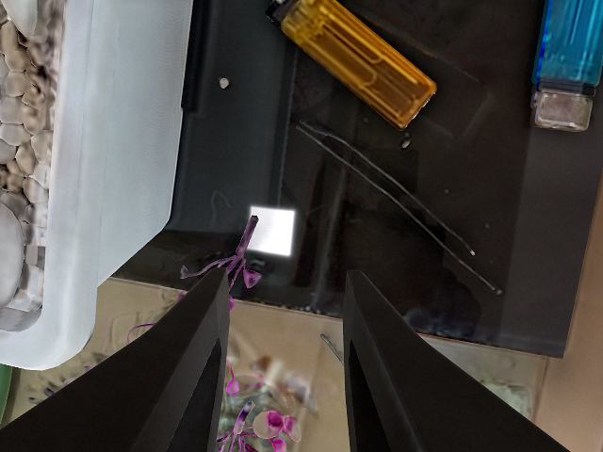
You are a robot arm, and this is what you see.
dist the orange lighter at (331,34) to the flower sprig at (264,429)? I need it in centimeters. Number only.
17.0
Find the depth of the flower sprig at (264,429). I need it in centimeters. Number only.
23.3
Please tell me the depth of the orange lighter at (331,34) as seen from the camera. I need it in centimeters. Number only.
23.3
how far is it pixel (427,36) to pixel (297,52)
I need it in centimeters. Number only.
5.7
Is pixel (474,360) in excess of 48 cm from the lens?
nope
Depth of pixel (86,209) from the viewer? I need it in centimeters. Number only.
13.8
